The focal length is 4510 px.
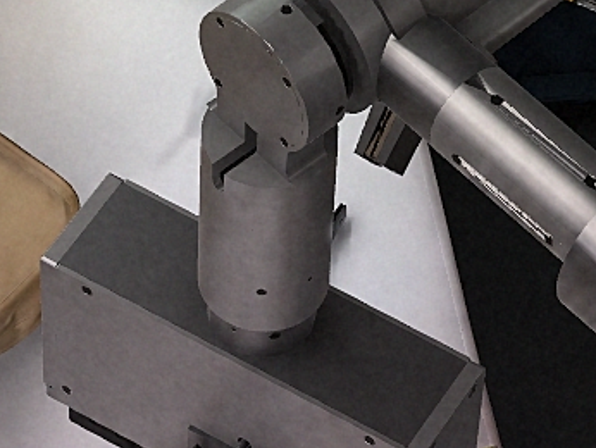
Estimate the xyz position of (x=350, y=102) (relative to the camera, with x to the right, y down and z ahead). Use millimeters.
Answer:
(16, -38, 1407)

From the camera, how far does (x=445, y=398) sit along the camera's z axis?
1.488 metres

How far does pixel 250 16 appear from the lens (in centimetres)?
137.6

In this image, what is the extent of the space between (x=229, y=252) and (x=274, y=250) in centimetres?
1.6

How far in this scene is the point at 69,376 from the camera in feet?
5.128

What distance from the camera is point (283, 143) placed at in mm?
1400

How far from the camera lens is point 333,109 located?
138.4 cm

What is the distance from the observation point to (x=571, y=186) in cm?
135.2

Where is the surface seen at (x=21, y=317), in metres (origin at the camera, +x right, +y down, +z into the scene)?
(-0.109, 0.037, 1.787)

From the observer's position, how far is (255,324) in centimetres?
147.3

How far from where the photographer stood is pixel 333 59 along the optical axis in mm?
1377

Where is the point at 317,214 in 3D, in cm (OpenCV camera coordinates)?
(0.6, -0.3, 143.4)

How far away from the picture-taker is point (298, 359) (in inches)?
58.86
